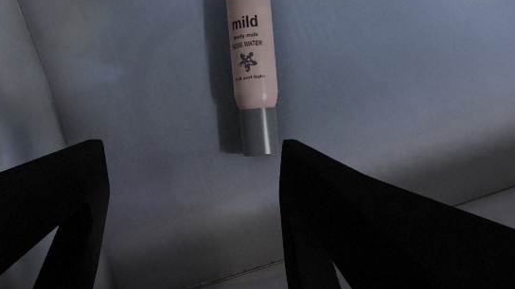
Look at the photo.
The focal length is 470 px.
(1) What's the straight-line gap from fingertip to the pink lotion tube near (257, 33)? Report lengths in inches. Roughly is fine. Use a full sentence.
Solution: Measured from the fingertips, the pink lotion tube near (257, 33) is 5 inches away.
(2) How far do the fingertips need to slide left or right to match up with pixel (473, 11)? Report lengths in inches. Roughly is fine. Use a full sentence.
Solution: The lateral move that lines the hand up with pixel (473, 11) is 5 inches to the right.
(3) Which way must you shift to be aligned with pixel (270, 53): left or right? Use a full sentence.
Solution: To line up with pixel (270, 53), the gripper must shift right.
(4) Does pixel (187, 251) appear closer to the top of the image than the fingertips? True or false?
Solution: False.
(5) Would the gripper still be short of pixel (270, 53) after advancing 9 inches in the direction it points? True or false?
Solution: False
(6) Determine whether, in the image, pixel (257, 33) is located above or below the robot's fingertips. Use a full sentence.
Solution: Pixel (257, 33) appears above the robot's fingertips in the image.
